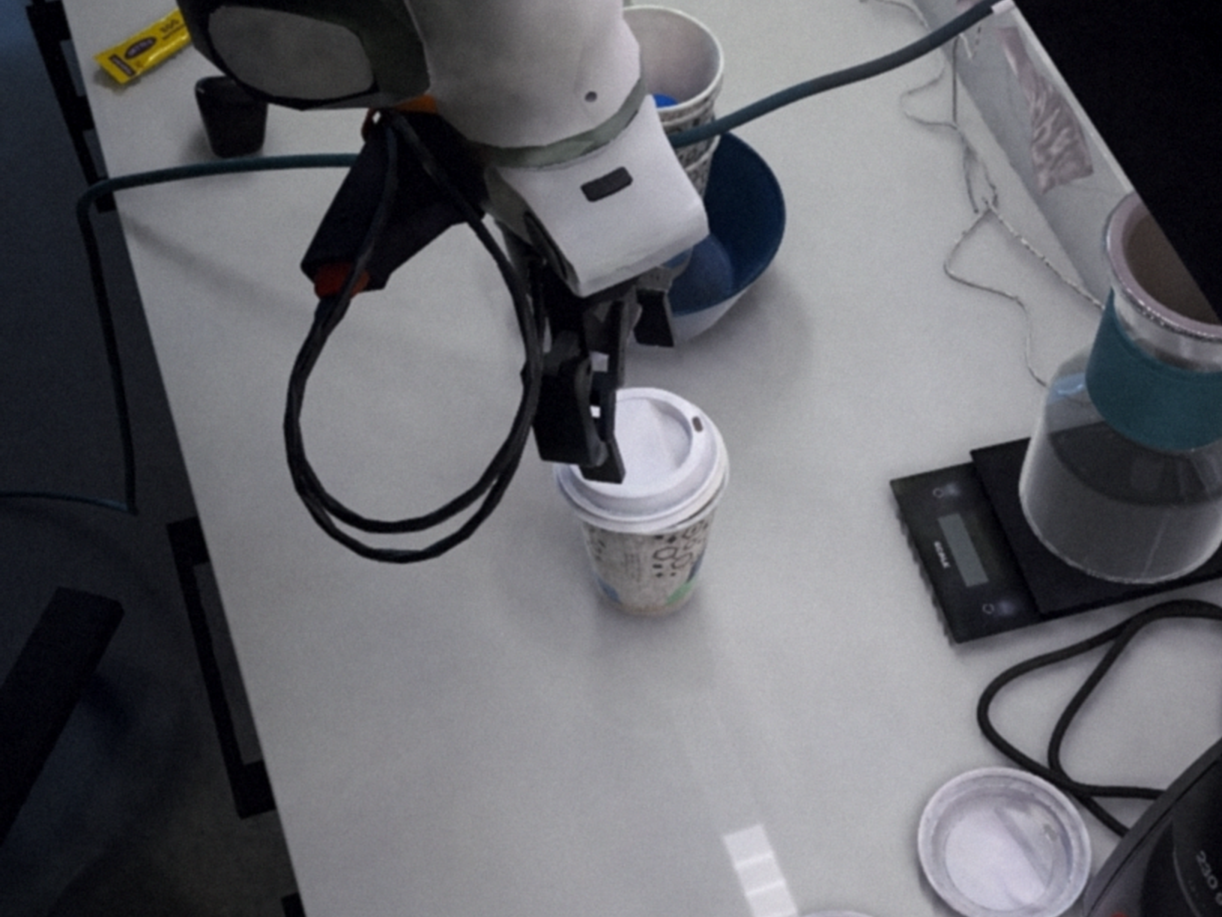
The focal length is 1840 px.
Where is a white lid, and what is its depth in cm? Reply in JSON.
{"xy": [973, 847], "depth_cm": 100.3}
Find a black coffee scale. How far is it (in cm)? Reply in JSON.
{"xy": [1013, 585], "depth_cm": 107.9}
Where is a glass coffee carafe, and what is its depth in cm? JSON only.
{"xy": [1137, 490], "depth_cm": 100.0}
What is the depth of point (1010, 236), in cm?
124.8
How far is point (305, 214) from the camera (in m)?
1.220
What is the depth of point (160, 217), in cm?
121.0
